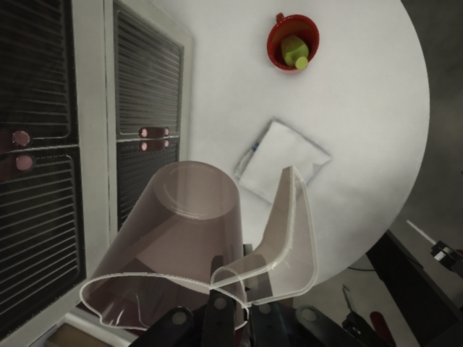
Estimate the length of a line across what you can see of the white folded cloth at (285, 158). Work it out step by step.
Physical size ~ 17.6 cm
Endpoints: (260, 195), (304, 132)
Size in the image = sqrt((304 - 260)**2 + (195 - 132)**2) = 77 px
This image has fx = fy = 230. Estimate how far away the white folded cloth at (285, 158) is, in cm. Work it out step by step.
Distance from the camera = focal length * physical size / size in the image = 230 * 17.6 / 77 = 52.6 cm
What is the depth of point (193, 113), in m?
0.57
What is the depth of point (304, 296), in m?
1.39
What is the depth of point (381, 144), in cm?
46.9
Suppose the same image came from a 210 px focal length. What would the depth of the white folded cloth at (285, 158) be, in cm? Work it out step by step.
Distance from the camera = focal length * physical size / size in the image = 210 * 17.6 / 77 = 48.0 cm
